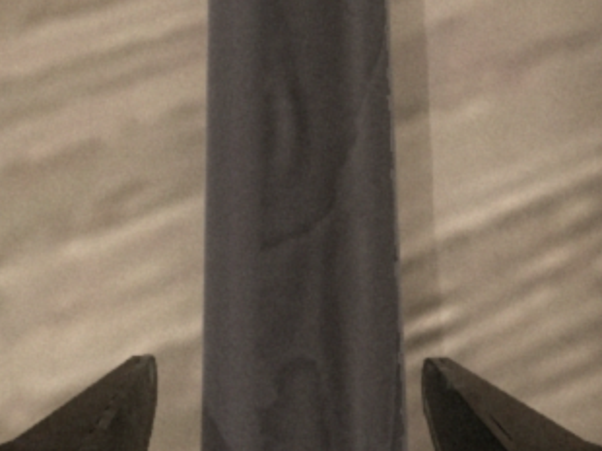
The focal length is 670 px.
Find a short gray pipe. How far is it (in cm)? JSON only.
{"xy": [296, 381], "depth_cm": 7.7}
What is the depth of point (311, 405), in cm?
7.6
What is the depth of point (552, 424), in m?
0.062
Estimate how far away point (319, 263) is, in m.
0.080
